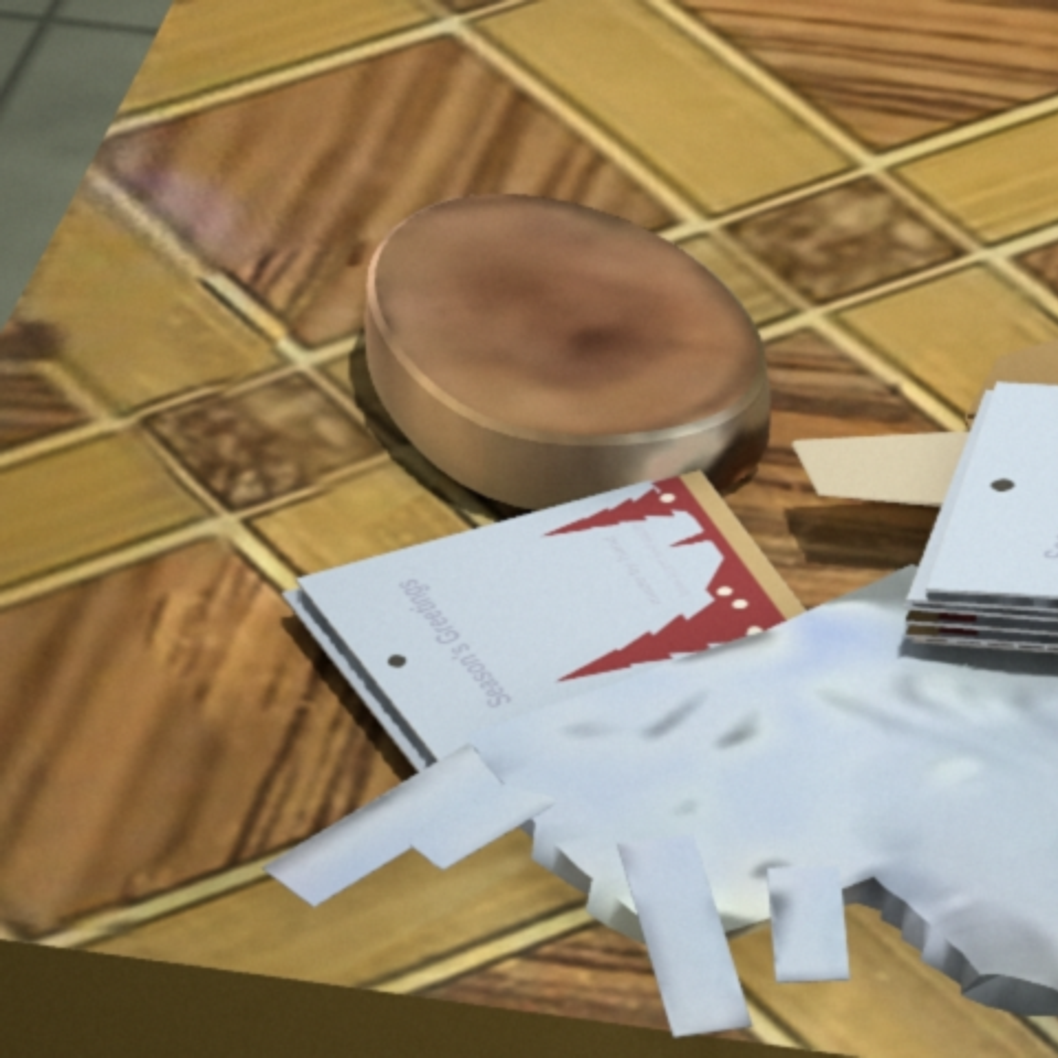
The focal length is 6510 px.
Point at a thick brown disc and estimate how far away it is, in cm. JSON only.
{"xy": [523, 386], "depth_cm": 118.0}
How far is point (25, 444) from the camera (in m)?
1.19
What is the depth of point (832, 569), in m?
1.17
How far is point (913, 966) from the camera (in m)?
1.07
